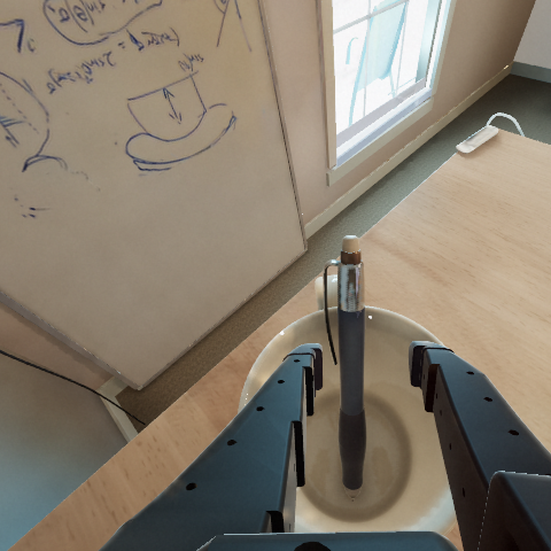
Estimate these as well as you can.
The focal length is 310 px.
Question: how far should the hand go to the side and up or down to be in front of the hub at pixel x=478, y=140
(in mm) Use a full sentence.
Answer: Depth aside, aligning with the hub at pixel x=478, y=140 needs a move of 167 millimetres to the right and 96 millimetres up.

Question: For alignment with the spot at pixel x=392, y=386, would you move the gripper left or right? Use a full sentence.
Answer: To center on the spot at pixel x=392, y=386, the arm must translate right.

Question: Tell me the along-axis distance from the gripper's tips to the dark blue pen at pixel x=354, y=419. (in mm) Use a full sentence.
Answer: For the fingertips to be even with the dark blue pen, the arm must advance 20 millimetres.

Question: Is the spot at pixel x=502, y=333 located at the right of the gripper, in this picture?
Answer: Yes.

Question: Compute the depth of the hub at pixel x=478, y=140 in camera coordinates. (in mm) Use a full sentence.
Answer: Measured from the camera, the hub at pixel x=478, y=140 is 356 millimetres away.

